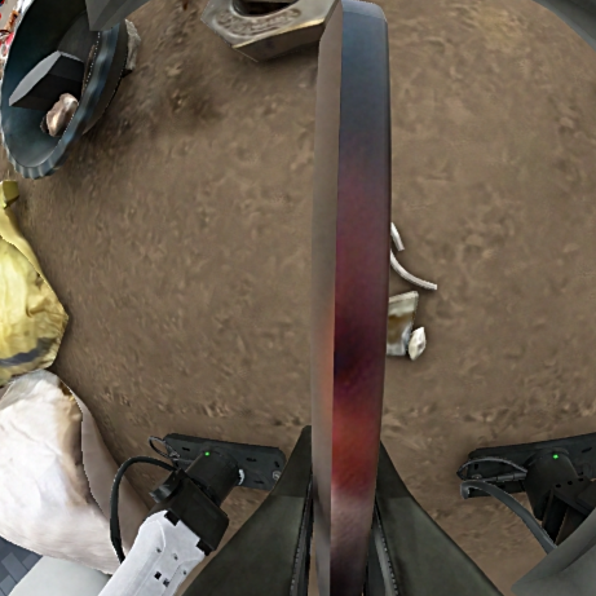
### The point at (491, 303) — depth? Write numbers in words.
twenty-six centimetres

### The long thin plate near (349, 177) — depth? Write numbers in words.
four centimetres

### The white sack near (35, 464) — depth? Write numbers in words.
thirty centimetres

### The point at (40, 318) — depth? Write numbers in words.
forty-three centimetres

### The point at (211, 555) — depth? Write numbers in words.
fifty-one centimetres

### The point at (282, 170) — depth? Write numbers in words.
thirty centimetres

### Which one is closer to the lens, the point at (48, 225) or the point at (543, 160), in this image?
the point at (543, 160)

### How far does the camera sit from the point at (5, 189)? Write numbers in words.
forty-three centimetres

